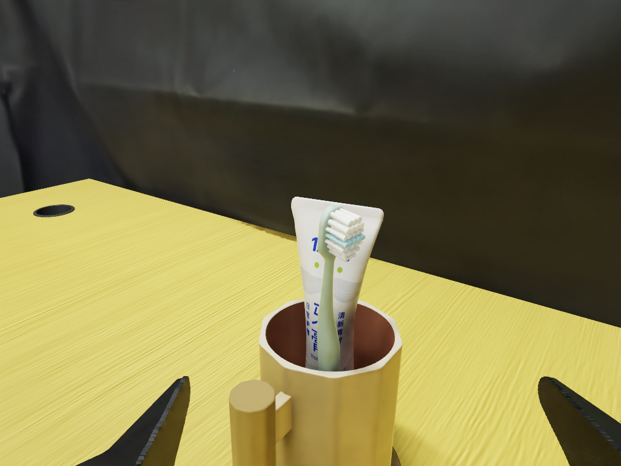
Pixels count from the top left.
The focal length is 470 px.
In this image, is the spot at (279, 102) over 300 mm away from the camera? yes
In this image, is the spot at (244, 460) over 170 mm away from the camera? yes
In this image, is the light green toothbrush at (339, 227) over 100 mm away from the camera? yes
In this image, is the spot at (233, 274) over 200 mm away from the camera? yes
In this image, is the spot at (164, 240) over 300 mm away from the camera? yes
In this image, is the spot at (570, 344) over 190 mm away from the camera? yes
